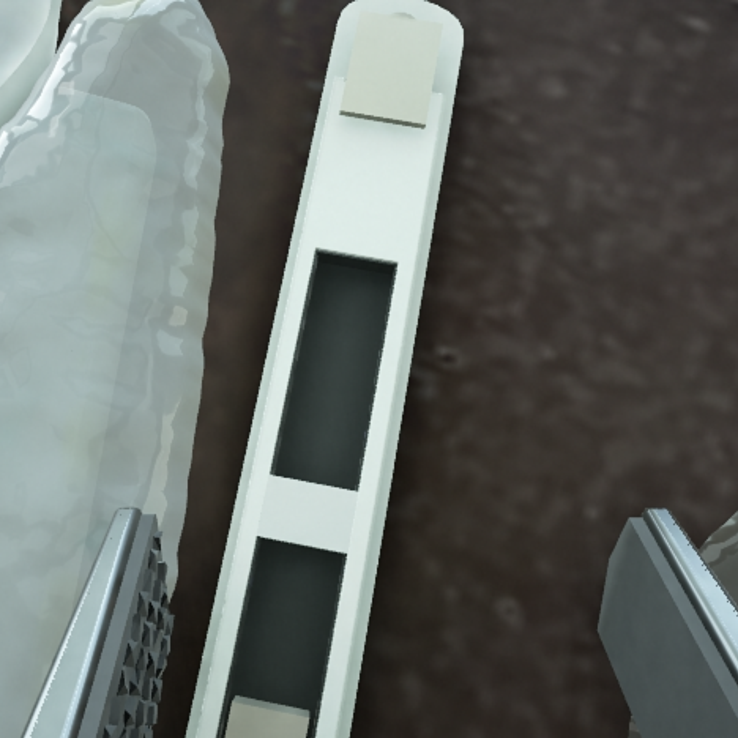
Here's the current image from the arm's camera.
With respect to the gripper tips, the lateral displacement of the spot at (577,563) is 4 cm right.
To reach the spot at (547,287), the hand has to go right.
To grasp the white window lock near (320,508), the jaws have to slide left.
The along-axis distance from the fingertips to the white window lock near (320,508) works out to 1 cm.
